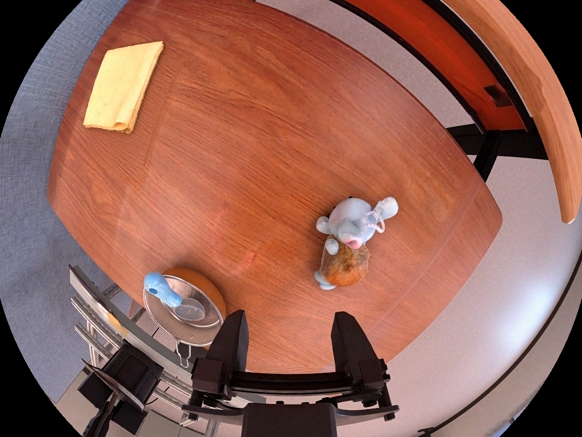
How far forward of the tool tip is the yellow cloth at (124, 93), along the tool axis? About 106 millimeters.
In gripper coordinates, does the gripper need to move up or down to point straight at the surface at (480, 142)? You'd move up.
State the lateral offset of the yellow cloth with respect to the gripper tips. Best guess: 179 millimeters left.
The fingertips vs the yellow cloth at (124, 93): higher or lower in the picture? The fingertips are lower in the picture.
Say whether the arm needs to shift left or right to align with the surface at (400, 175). right
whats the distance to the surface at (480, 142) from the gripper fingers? approx 387 millimeters
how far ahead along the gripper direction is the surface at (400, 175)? 93 millimeters in the pointing direction.
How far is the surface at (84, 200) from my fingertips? Something like 297 millimeters.
